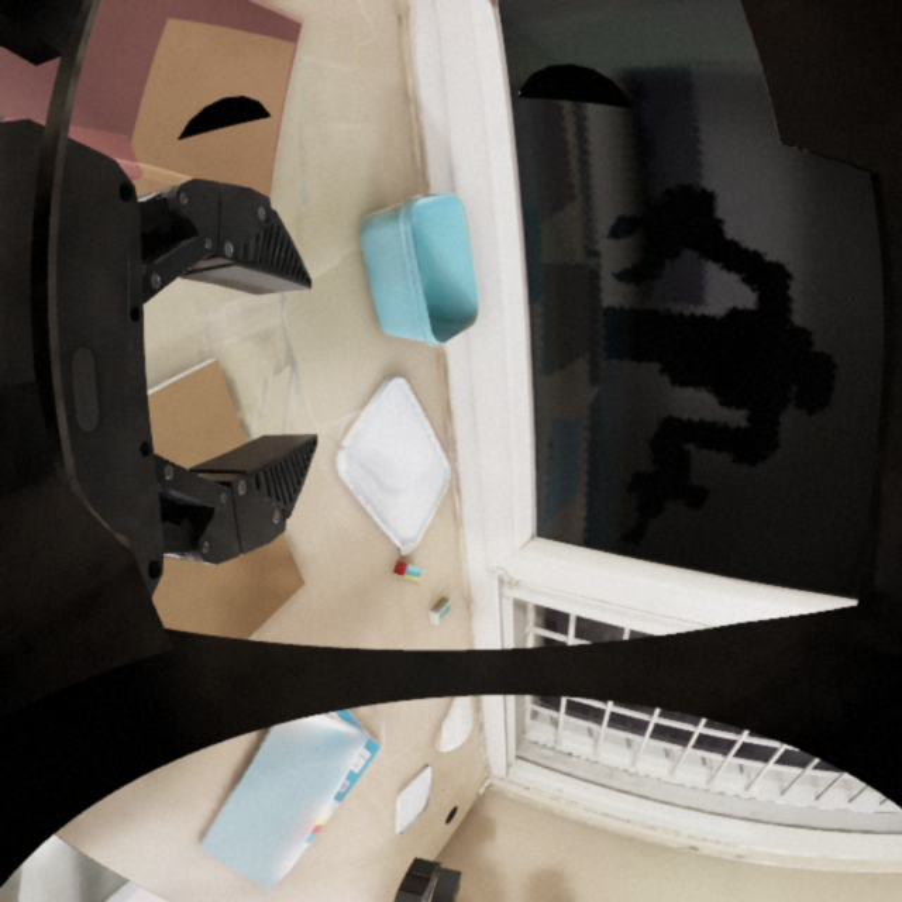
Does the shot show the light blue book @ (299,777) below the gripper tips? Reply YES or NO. YES
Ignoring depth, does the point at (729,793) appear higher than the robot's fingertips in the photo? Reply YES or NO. NO
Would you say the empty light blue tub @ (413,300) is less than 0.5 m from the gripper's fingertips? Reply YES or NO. YES
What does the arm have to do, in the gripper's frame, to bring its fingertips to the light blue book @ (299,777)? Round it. 0.09 m left / 0.41 m down / 0.10 m forward
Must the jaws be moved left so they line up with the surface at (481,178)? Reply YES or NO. NO
